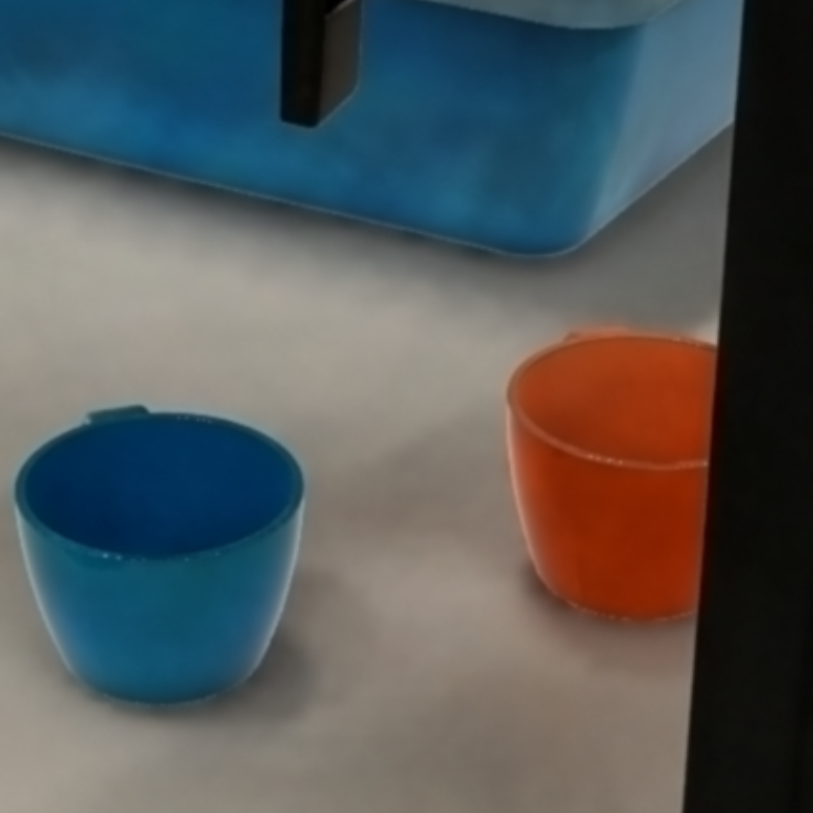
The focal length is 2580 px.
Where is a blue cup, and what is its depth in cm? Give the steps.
Position in the image: (123, 574)
Edges: (19, 537), (290, 576)
Size in the image = sqrt((290 - 19)^2 + (576 - 537)^2) = 274 px
Physical size: about 5.5 cm
Depth = focal length * physical size / size in the image = 2580 * 5.5 / 274 = 51.8 cm
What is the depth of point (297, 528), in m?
0.518
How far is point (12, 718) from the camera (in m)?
0.523
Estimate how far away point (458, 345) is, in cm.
65.9
